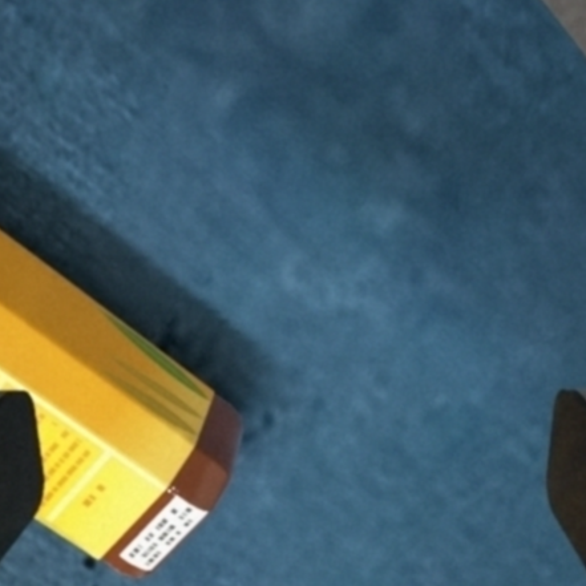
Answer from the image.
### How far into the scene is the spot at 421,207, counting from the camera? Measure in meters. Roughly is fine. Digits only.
0.24

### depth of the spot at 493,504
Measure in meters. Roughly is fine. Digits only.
0.27

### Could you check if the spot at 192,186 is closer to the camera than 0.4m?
yes

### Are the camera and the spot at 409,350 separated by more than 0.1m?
yes

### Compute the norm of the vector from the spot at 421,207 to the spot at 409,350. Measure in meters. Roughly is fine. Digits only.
0.06

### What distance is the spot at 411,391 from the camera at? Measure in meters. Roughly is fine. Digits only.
0.26

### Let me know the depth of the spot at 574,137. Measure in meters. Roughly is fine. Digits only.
0.23

